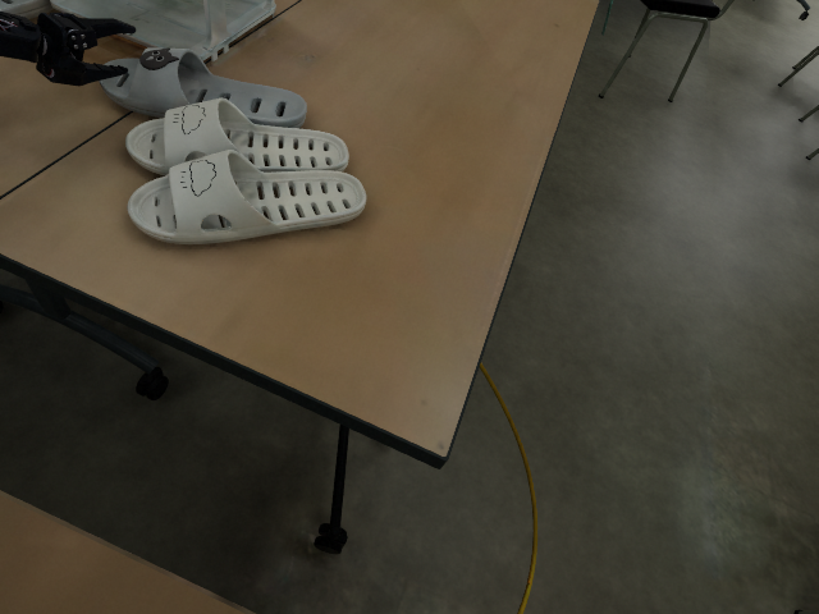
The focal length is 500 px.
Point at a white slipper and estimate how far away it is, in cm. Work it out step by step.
Pixel: (188, 128)
Opposite edges: (125, 139), (329, 133)
Apparent size = √((329 − 125)² + (139 − 133)²) = 204 px
True size ≈ 25.2 cm
Depth = focal length × true size / apparent size = 500 × 25.2 / 204 = 61.8 cm
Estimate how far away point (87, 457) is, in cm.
105.8
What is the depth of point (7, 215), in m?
0.521
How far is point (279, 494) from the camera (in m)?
1.098
